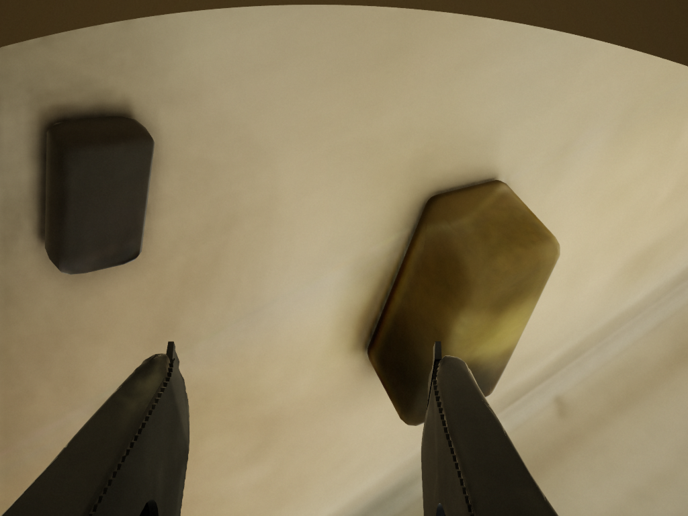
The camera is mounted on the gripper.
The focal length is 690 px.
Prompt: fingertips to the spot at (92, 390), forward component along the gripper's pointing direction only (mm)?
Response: About 56mm.

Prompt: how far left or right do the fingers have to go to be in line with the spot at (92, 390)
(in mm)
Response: 64mm left.

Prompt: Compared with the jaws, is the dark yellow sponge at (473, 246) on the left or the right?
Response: Right.

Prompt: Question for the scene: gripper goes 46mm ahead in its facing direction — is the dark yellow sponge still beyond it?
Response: Yes.

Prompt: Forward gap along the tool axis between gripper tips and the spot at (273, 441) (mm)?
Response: About 94mm.

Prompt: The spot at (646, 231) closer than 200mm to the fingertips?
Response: No.

